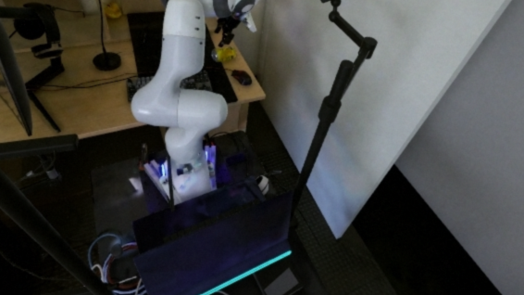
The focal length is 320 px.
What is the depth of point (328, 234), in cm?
190.3
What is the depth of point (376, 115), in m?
1.328
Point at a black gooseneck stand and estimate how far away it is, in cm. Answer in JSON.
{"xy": [108, 64], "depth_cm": 146.7}
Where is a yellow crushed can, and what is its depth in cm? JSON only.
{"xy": [218, 57], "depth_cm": 159.8}
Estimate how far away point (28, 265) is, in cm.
151.9
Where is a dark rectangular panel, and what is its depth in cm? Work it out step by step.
Location: (169, 268)
Edges: (138, 271), (290, 211)
Apparent size = √((290 - 138)² + (271 - 211)²) = 163 px
Physical size ≈ 38.8 cm
Distance = focal length × physical size / apparent size = 320 × 38.8 / 163 = 76.2 cm
